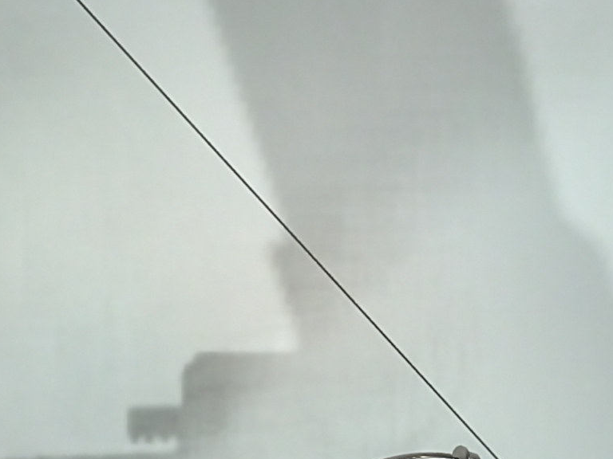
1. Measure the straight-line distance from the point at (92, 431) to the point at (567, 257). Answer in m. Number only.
0.131
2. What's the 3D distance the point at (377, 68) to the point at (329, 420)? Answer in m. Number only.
0.090
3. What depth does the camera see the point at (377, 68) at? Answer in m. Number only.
0.136
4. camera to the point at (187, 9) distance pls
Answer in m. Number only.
0.130
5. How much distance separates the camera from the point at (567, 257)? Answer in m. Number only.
0.143
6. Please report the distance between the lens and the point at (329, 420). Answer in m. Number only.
0.132
